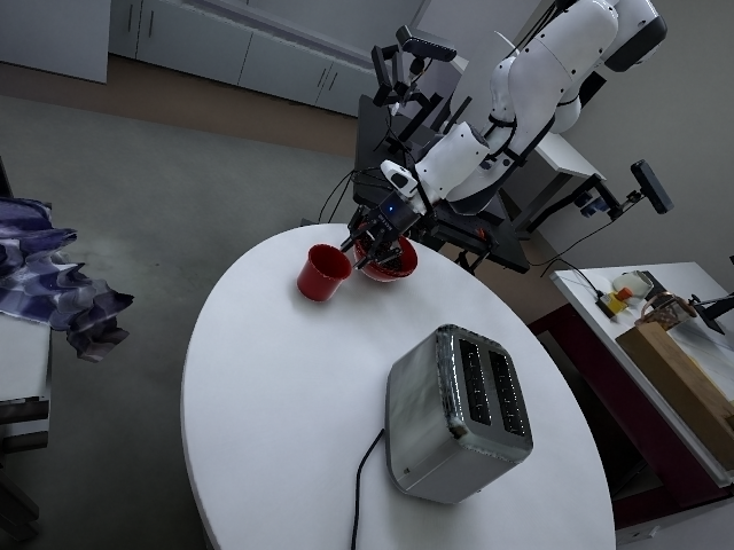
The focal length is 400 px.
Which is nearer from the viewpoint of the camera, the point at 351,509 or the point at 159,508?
the point at 351,509

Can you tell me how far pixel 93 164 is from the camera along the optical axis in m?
1.740

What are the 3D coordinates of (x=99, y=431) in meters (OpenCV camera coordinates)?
(-0.752, 0.440, 1.131)

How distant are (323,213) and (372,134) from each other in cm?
96.4

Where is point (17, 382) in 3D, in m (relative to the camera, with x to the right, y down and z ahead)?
(-0.534, 0.164, 0.615)

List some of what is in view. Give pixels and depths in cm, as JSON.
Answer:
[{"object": "red mug", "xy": [320, 281], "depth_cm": 76.4}, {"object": "silver toaster", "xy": [453, 439], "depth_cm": 53.7}, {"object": "long cardboard box", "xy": [685, 377], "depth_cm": 122.5}, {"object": "blue checkered cloth", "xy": [23, 289], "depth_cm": 71.4}]

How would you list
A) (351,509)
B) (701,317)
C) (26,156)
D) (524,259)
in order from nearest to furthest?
(351,509)
(524,259)
(26,156)
(701,317)

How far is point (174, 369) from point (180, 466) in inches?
12.34

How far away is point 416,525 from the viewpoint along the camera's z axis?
610 millimetres

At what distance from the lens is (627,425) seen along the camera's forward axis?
1.318 metres

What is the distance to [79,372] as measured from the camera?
1202 millimetres

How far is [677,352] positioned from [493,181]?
3.327 ft

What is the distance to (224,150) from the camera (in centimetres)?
224.8

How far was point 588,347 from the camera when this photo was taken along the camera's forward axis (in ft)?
4.608

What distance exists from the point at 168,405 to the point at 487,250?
109.3cm

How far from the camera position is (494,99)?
1084mm

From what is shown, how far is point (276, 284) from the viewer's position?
788 millimetres
